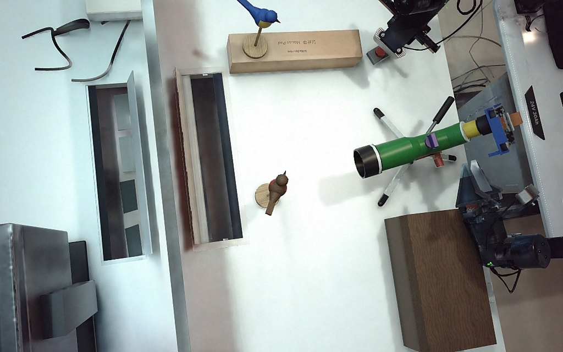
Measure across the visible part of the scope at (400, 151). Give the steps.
True size ≈ 21.7 cm
Opposite edges: (355, 165), (464, 132)
Size in the image = √((464 − 355)² + (165 − 132)²) = 114 px
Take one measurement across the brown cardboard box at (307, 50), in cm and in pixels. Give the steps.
True size ≈ 30.1 cm
Opposite edges: (227, 53), (361, 48)
Size in the image = √((361 − 227)² + (53 − 48)²) = 134 px
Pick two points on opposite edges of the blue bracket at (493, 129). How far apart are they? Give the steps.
True size ≈ 4.1 cm
Opposite edges: (481, 132), (503, 128)
Size in the image = √((503 − 481)² + (132 − 128)²) = 22 px
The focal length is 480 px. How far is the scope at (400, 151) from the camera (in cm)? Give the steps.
Depth = focal length × true size ÷ size in the image = 480 × 21.7 ÷ 114 = 91.4 cm
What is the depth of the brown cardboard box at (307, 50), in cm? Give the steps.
Depth = focal length × true size ÷ size in the image = 480 × 30.1 ÷ 134 = 107.8 cm
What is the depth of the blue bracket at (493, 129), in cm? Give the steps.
Depth = focal length × true size ÷ size in the image = 480 × 4.1 ÷ 22 = 89.5 cm
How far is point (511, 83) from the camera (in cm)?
123.9
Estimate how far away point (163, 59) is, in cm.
105.4
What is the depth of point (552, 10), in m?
1.257
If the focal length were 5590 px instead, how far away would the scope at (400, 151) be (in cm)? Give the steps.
Depth = focal length × true size ÷ size in the image = 5590 × 21.7 ÷ 114 = 1064.1 cm
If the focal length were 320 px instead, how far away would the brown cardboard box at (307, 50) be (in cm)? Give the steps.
Depth = focal length × true size ÷ size in the image = 320 × 30.1 ÷ 134 = 71.9 cm
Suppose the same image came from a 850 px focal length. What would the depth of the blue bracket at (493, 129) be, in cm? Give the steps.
Depth = focal length × true size ÷ size in the image = 850 × 4.1 ÷ 22 = 158.4 cm
